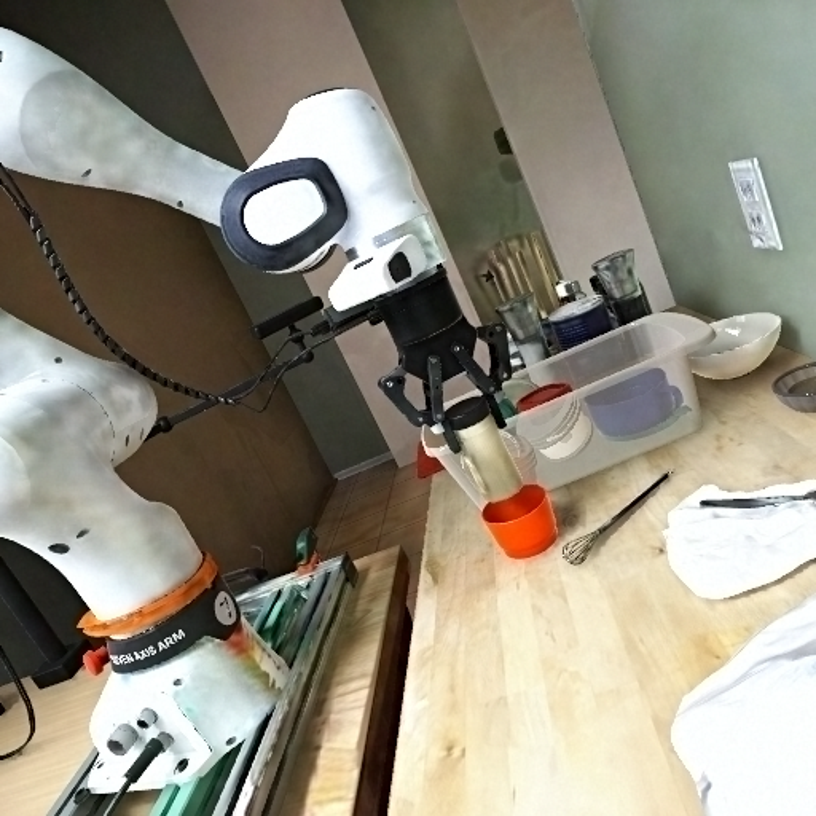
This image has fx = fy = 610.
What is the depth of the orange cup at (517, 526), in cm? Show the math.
Physical size: about 6.7 cm
Edges: (494, 537), (552, 510)
Size in the image = sqrt((552 - 494)^2 + (537 - 510)^2) = 64 px
Distance = focal length * physical size / size in the image = 610 * 6.7 / 64 = 63.9 cm
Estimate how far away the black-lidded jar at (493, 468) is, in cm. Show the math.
Physical size: about 8.7 cm
Edges: (472, 425), (507, 498)
Size in the image = sqrt((507 - 472)^2 + (498 - 425)^2) = 81 px
Distance = focal length * physical size / size in the image = 610 * 8.7 / 81 = 65.5 cm
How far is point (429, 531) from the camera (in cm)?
79.9
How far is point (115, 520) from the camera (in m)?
0.534
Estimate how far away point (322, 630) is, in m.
0.717
